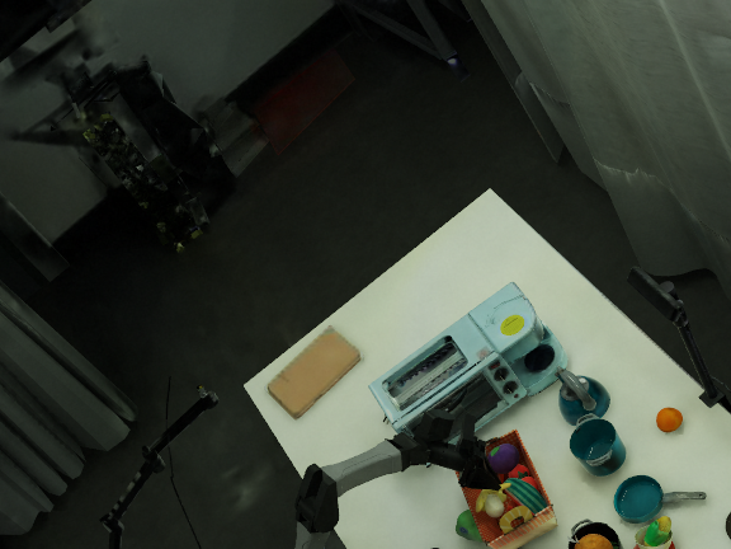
Q1. The brown board or the yellow toy at (494, 506): which one is farther away from the camera?
[A] the brown board
[B] the yellow toy
A1. [A] the brown board

Q2. Teleop here, how wide is the teal pot at (608, 449) so I can set the jaws?
[A] 0.05 meters
[B] 0.15 meters
[C] 0.08 meters
A2. [B] 0.15 meters

Q3. So how far away from us is the teal kettle at (592, 404) in this picture?
[A] 7.76 meters
[B] 1.71 meters
[C] 3.64 meters
A3. [C] 3.64 meters

Q4. Range to the teal frying pan?
[A] 9.21 meters
[B] 2.13 meters
[C] 5.65 meters
[D] 3.47 meters
A4. [D] 3.47 meters

Q5. What is the distance between the camera and the teal pot at (608, 449)?
[A] 2.15 meters
[B] 3.60 meters
A5. [B] 3.60 meters

